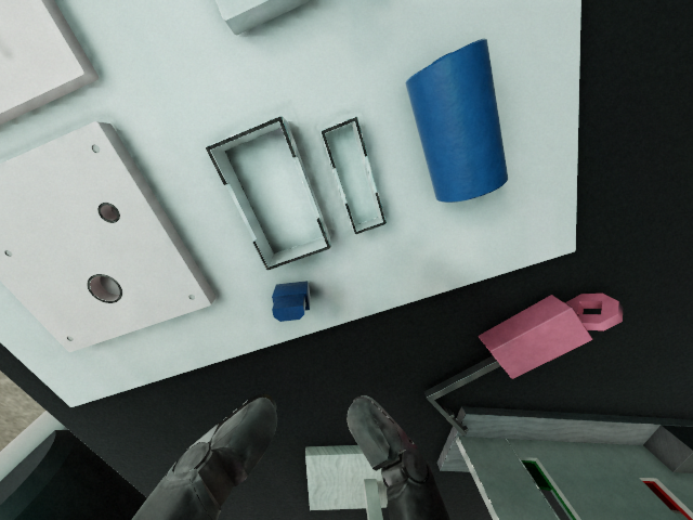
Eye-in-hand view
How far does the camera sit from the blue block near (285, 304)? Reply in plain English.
It's roughly 14.1 cm from the lens.
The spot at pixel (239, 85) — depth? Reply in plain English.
Maybe 12.0 cm.
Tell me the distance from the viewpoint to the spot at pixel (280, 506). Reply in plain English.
Looks like 27.1 cm.
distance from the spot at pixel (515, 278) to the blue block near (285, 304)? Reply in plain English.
That's roughly 15.6 cm.
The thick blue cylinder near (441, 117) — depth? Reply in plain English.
Around 11.0 cm.
